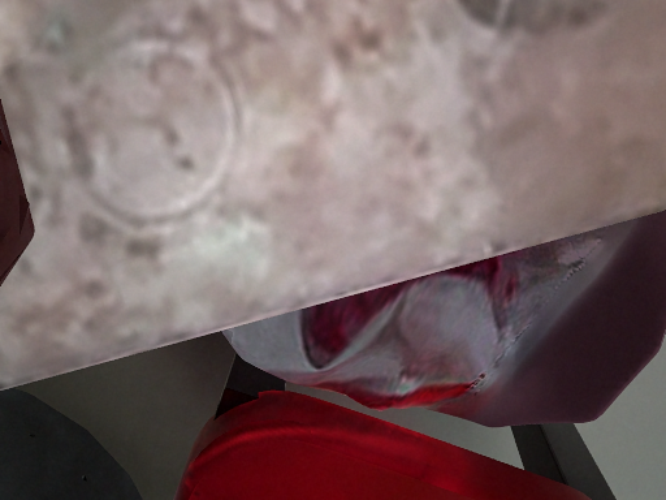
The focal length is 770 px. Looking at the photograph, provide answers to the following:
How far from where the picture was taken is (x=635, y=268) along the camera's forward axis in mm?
530

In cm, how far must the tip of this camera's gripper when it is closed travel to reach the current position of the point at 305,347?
39.6

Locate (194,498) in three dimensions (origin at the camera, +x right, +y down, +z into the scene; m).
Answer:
(-0.082, 0.147, 0.455)

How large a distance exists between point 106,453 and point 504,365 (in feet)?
1.577

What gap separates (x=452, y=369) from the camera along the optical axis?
58.2 cm

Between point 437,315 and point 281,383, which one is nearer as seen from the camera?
point 281,383

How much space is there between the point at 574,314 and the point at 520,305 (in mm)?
48

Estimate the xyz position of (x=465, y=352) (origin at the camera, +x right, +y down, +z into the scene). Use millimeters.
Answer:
(103, 79, 596)

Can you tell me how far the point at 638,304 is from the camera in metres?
0.534

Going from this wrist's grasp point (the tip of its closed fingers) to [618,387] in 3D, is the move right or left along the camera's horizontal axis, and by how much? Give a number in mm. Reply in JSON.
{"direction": "right", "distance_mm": 202}

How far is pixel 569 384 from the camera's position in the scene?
1.924 ft

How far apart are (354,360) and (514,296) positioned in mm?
214

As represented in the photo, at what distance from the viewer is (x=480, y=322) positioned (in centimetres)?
62.0

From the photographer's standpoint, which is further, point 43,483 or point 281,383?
point 43,483

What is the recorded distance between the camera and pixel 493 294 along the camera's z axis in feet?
2.127

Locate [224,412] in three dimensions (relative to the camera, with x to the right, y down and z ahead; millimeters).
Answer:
(-69, 103, 489)

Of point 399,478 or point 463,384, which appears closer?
point 399,478

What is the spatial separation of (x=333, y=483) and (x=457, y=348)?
0.179 meters

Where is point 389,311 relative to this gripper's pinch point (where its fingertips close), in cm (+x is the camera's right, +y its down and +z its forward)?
(3.7, 5.3, 45.0)

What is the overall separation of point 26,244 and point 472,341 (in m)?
0.552

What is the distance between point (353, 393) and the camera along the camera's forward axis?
0.508m

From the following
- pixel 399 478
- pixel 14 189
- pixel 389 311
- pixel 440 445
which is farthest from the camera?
pixel 389 311

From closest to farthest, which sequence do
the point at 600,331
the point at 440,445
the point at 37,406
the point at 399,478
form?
the point at 399,478 → the point at 440,445 → the point at 600,331 → the point at 37,406

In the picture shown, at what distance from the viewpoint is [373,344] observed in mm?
494

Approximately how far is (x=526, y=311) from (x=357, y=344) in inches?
8.43

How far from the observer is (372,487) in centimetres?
45.2
